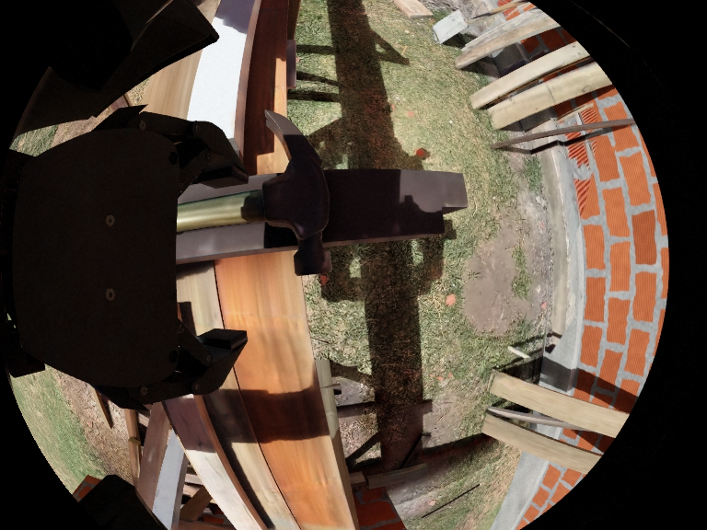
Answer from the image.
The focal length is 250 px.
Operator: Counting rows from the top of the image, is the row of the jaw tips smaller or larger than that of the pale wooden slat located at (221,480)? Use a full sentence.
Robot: The row number is smaller for the jaw tips.
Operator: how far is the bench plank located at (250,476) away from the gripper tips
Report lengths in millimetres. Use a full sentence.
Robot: The gap from the gripper tips to the bench plank located at (250,476) is around 331 millimetres.
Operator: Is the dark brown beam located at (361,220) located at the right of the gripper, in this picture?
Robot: yes
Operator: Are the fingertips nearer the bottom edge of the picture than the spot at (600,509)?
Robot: No.
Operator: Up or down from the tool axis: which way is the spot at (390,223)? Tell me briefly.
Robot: Go up.
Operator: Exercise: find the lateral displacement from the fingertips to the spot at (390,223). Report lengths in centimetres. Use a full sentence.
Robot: The TCP must translate sideways to align with the spot at (390,223), by 10.3 centimetres to the right.
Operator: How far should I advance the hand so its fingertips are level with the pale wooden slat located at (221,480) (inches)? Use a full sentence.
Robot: Along the gripper's pointing direction, the pale wooden slat located at (221,480) lies ahead of the fingertips by 1.6 inches.
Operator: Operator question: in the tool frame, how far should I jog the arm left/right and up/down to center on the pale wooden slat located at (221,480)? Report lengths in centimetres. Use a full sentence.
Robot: The gripper should go 10.9 centimetres to the left and 30.2 centimetres down.
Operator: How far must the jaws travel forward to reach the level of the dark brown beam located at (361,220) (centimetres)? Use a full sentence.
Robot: The forward distance from the fingertips along the gripper's pointing direction to the dark brown beam located at (361,220) is 6.2 centimetres.
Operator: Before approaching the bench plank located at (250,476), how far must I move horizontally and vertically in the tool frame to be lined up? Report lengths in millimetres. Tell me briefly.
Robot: Shift 80 millimetres to the left and 312 millimetres down.
